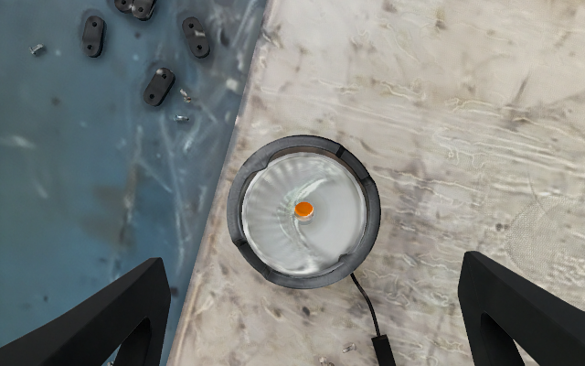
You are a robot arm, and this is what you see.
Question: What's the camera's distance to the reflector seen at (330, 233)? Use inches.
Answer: 7.6 in

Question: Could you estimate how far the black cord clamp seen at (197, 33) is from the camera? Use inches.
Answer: 9.1 in

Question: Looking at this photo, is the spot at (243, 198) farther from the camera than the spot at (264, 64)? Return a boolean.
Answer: false

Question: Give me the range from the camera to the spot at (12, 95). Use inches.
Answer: 9.4 in

